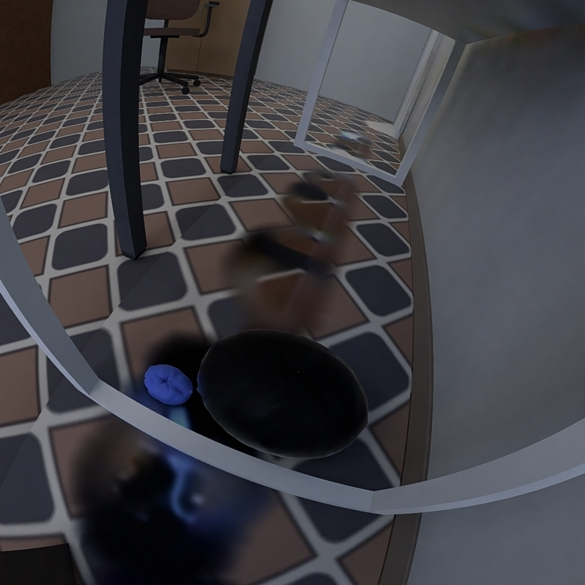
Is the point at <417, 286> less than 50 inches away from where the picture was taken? yes
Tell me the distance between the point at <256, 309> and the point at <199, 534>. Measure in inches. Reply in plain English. Around 15.4 inches, point to point.
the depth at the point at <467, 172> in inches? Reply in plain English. 22.4 inches from the camera.
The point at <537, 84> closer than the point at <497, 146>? yes
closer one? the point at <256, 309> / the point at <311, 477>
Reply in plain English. The point at <311, 477> is nearer the lens.
